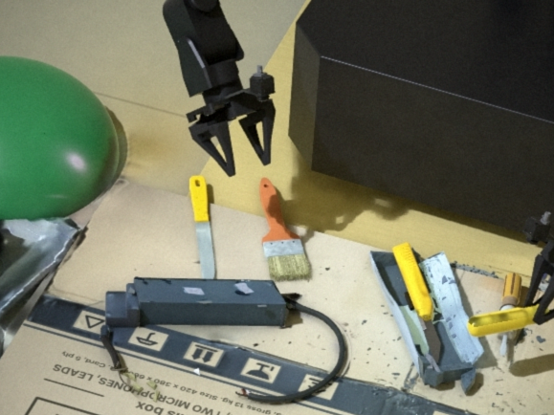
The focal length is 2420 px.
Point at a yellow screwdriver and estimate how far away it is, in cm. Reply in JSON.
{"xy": [518, 317], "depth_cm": 320.6}
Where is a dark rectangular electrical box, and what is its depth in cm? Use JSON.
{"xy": [198, 299], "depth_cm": 327.9}
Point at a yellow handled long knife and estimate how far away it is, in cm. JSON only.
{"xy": [200, 208], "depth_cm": 347.0}
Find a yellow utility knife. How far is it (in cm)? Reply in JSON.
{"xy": [405, 251], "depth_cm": 339.8}
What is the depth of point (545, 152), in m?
3.35
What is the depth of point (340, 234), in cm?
348.0
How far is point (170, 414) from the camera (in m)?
3.17
